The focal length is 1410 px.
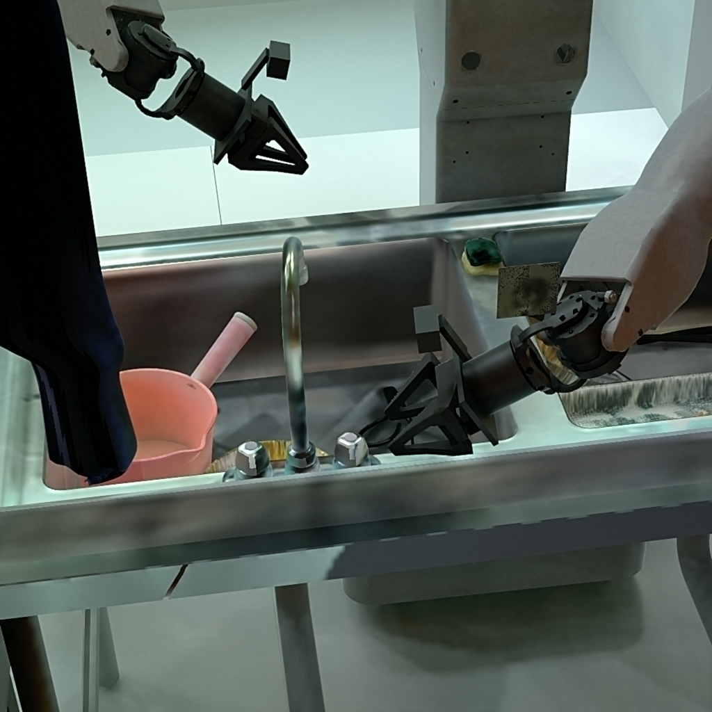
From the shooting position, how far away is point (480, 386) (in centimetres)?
135.1

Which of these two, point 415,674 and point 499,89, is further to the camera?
point 415,674

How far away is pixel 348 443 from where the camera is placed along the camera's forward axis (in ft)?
4.621

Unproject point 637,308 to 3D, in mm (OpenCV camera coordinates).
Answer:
(263, -45, 1319)

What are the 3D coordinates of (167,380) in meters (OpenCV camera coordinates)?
(-0.230, 0.030, 1.726)

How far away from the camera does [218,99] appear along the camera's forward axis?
5.043ft

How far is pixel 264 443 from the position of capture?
1693 millimetres

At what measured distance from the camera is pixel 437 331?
1312 mm

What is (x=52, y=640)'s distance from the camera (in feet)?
7.509

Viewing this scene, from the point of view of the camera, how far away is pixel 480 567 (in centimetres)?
223.0

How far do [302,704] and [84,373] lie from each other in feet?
2.219

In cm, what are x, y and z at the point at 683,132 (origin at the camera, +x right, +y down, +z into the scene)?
(32.8, -22.4, 141.6)

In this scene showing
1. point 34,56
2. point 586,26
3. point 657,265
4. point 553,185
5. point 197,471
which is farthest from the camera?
point 553,185

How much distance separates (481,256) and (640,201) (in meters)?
0.360

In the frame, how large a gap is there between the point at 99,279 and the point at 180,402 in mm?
582

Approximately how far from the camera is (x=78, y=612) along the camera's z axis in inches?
91.99

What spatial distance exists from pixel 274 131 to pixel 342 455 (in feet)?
1.241

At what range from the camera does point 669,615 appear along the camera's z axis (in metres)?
2.299

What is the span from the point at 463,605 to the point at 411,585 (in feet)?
0.449

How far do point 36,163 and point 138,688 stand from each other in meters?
1.314

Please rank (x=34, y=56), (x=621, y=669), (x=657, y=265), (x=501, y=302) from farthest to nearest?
(x=621, y=669) > (x=657, y=265) > (x=501, y=302) > (x=34, y=56)

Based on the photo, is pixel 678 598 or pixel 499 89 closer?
pixel 499 89
